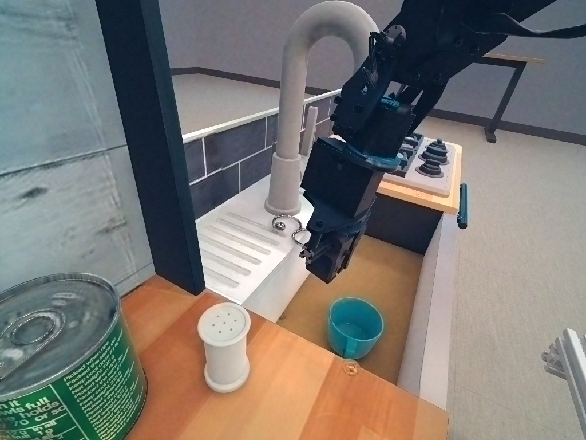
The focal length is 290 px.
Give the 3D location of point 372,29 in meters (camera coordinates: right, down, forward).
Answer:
(0.066, -0.158, 0.239)

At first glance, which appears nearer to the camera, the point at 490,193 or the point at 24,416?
the point at 24,416

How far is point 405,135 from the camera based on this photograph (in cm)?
18.7

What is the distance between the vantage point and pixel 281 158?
0.337 meters

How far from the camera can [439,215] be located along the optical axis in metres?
0.448

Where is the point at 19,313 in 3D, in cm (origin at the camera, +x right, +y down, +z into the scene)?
(-12.9, 4.4, 13.6)

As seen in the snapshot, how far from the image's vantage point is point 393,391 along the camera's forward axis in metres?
0.195

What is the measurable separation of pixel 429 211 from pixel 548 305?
0.952m

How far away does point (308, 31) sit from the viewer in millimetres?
263

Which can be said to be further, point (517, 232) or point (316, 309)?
point (517, 232)

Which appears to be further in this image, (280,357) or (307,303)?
(307,303)

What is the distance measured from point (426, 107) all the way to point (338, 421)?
0.203 meters

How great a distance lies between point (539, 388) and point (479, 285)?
37.6cm

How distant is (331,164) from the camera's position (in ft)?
0.672

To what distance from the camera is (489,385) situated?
2.482 feet

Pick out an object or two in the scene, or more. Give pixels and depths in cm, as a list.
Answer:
- knob [434,153]: 55.7 cm
- white pepper shaker [225,317]: 17.2 cm
- tap spout [352,27]: 24.1 cm
- green can [112,394]: 14.1 cm
- teal cup [365,328]: 34.3 cm

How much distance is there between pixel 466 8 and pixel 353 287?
345 millimetres

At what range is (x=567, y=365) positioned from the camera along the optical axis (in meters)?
0.244
